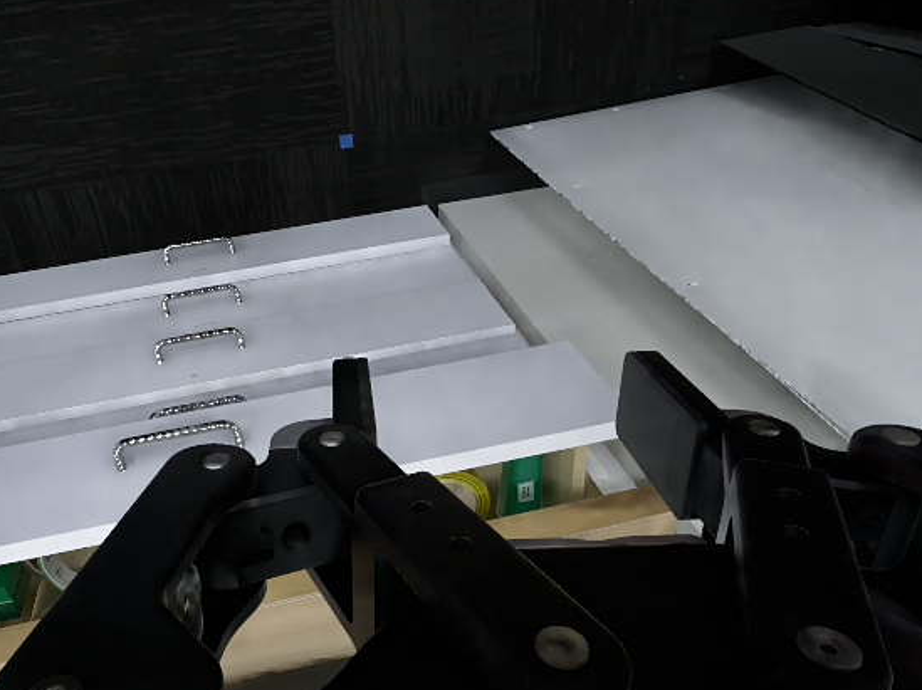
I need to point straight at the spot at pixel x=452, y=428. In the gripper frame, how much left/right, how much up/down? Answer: right: 2.2 in / down: 8.1 in
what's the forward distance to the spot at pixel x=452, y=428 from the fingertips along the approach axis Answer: 15.1 in
